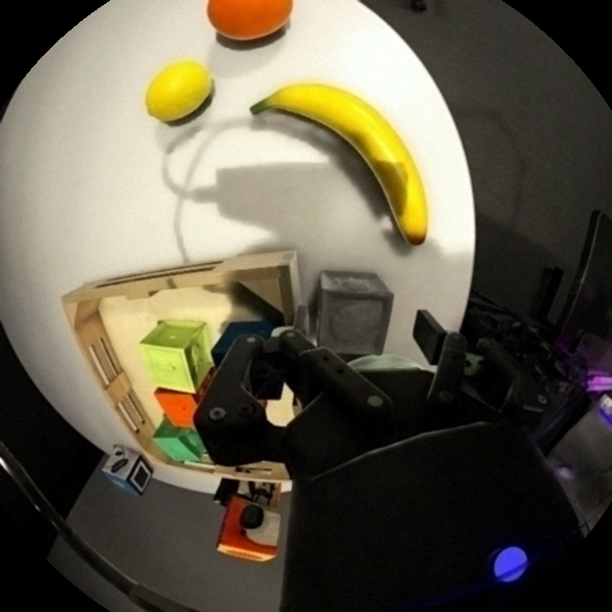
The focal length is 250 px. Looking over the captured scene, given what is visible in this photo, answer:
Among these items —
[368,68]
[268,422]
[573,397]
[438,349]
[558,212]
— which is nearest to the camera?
[268,422]

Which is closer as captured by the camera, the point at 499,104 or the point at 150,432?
the point at 150,432

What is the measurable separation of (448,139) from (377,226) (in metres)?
0.115

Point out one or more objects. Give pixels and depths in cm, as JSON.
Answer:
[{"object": "yellow lemon", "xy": [191, 78], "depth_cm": 12.2}, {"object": "grey cube", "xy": [368, 313], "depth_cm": 18.2}, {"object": "yellow banana", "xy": [394, 160], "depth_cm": 15.4}, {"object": "colourful picture cube", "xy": [259, 535], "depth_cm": 22.9}, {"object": "light green cube", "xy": [181, 345], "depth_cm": 21.1}, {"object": "number cube", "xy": [139, 474], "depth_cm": 36.7}]

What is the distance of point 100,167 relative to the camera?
186 mm

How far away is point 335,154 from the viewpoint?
185mm

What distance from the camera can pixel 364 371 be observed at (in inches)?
3.82

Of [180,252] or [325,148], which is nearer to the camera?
[325,148]

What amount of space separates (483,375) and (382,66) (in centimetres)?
25.9

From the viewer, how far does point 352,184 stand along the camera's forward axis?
0.639 feet

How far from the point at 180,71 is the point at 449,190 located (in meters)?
0.254

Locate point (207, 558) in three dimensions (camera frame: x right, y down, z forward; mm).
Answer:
(-372, 959, 544)

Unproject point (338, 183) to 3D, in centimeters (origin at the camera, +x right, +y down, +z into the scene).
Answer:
(2.7, -10.5, 19.5)

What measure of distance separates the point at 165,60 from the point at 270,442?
1.099ft

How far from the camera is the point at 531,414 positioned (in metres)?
0.064

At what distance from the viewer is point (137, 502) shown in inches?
25.84

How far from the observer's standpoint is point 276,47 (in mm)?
141

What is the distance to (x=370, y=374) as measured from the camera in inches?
3.73
